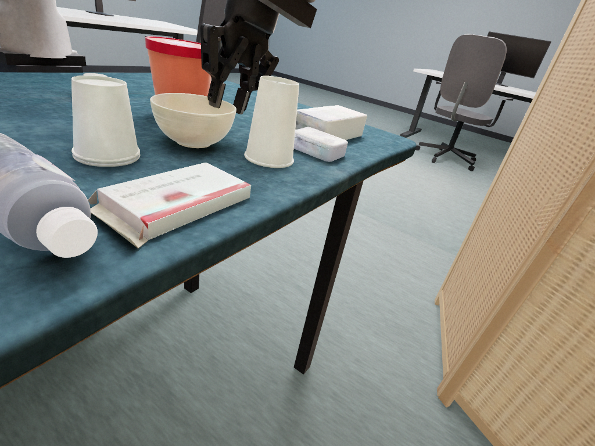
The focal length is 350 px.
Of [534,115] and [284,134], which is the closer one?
[284,134]

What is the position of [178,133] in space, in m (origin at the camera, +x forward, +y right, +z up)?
(0.470, -0.162, 0.122)

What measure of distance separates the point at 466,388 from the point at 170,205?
3.391 feet

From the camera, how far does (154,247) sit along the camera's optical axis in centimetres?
29.3

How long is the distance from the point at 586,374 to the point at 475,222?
654 millimetres

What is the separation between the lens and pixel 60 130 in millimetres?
481

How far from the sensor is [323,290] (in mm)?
917

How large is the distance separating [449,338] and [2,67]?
1.48m

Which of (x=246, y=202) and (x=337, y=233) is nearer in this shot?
(x=246, y=202)

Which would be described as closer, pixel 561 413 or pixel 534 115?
pixel 561 413

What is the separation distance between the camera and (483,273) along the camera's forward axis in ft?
3.50

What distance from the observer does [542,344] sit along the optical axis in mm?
800

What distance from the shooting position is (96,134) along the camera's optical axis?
0.39 meters

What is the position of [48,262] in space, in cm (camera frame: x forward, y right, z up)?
(25.6, -18.4, -2.9)

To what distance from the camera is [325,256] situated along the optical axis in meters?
0.88

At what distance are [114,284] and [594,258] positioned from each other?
85.3 centimetres

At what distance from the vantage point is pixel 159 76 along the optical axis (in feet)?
1.86
